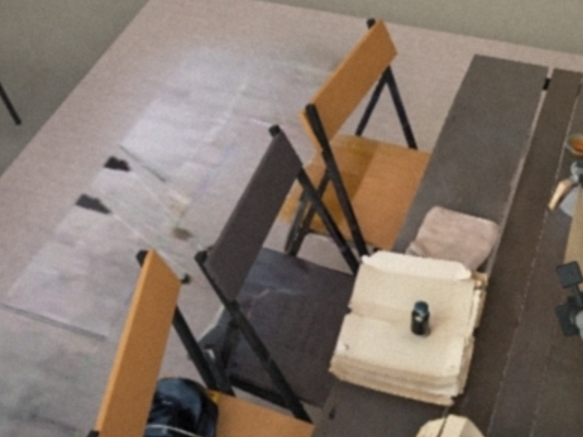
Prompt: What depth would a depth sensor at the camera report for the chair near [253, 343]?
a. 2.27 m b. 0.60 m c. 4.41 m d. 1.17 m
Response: a.

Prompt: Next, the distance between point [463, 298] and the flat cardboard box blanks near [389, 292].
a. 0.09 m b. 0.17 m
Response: b.

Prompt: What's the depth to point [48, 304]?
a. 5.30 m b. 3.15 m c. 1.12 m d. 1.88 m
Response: b.

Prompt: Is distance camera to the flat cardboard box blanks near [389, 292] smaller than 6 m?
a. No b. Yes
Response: b.

